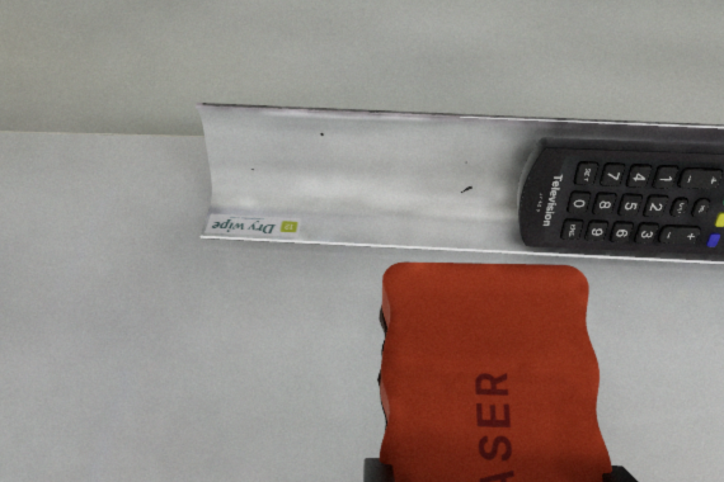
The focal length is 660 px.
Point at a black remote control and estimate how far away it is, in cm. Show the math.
Location: (612, 173)
Opposite edges: (713, 254), (717, 143)
Size in the image = √((717 - 713)² + (254 - 143)²) = 111 px
Actual size ≈ 5.3 cm
Distance = focal length · actual size / size in the image = 660 · 5.3 / 111 = 31.5 cm
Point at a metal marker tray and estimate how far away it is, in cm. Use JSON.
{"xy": [443, 192], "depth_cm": 33.4}
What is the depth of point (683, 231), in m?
0.30
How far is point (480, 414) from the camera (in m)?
0.16
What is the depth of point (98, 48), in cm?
52.2
